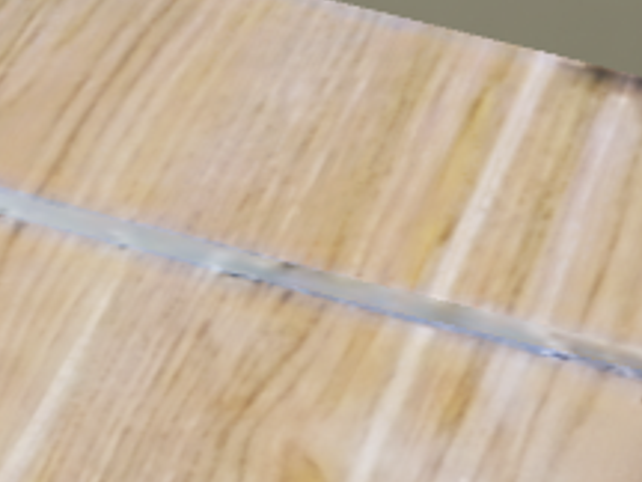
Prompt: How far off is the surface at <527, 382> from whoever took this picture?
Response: Close to 4.2 ft.

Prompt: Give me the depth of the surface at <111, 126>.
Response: Approximately 4.5 ft.

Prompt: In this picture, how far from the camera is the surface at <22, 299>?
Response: The depth is 4.2 ft.

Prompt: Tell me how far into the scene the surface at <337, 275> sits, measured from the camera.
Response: Approximately 4.3 ft.

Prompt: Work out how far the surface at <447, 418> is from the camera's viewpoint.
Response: Close to 4.1 ft.

